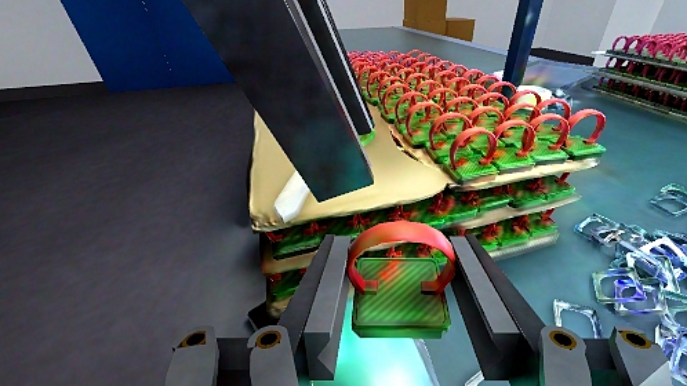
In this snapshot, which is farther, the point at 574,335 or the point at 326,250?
the point at 326,250

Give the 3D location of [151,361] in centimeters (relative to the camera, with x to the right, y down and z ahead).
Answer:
(-65.1, 59.1, 109.6)

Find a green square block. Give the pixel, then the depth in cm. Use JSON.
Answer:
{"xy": [409, 313], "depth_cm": 12.9}

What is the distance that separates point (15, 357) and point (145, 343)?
0.432 meters

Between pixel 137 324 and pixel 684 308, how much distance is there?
5.075ft

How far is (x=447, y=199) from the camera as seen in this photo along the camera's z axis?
33.9cm

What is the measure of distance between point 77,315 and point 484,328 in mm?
1695

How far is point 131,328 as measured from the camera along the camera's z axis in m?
1.224

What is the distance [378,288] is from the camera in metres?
0.142

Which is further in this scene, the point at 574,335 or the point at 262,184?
the point at 262,184

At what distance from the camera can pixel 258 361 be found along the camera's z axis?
70mm

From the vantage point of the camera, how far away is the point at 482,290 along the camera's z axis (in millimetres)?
95

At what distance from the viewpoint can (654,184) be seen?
45.4 centimetres

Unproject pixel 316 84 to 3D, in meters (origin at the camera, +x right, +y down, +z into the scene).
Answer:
(-0.006, -0.027, 0.080)

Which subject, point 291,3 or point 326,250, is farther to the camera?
point 326,250

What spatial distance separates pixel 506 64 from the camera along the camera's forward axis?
0.834 meters

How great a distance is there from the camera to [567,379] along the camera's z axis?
56 mm

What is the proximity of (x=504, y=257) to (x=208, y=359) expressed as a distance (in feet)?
1.208
